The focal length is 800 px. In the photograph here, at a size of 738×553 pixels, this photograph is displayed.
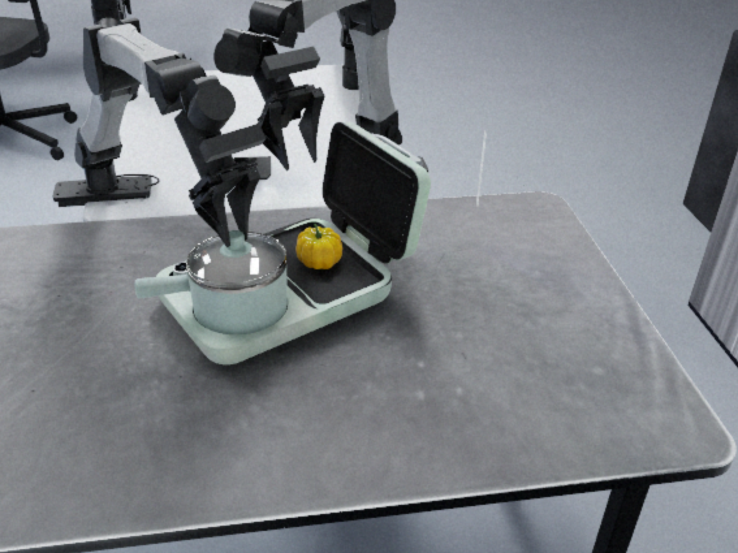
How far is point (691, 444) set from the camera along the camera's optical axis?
117.5cm

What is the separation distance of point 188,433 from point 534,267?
2.373ft

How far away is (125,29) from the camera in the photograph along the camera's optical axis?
1.320 meters

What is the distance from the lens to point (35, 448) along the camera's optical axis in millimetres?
1136

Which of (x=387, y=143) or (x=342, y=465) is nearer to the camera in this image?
(x=342, y=465)

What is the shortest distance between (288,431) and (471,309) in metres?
0.422

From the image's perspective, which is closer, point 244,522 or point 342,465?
point 244,522

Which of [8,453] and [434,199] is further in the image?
[434,199]

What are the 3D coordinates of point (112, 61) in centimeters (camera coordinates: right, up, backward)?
(-42.4, 35.5, -132.1)

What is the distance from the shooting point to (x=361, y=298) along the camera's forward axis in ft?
4.440

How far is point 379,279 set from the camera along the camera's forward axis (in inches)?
55.28

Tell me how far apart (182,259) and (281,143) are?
1.104 feet

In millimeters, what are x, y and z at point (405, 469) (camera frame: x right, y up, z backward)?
(51, -269, -1123)

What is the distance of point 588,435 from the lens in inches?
46.62

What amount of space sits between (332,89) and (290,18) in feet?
2.663

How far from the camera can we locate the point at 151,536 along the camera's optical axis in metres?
1.029

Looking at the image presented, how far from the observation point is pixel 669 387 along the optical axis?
4.171 feet
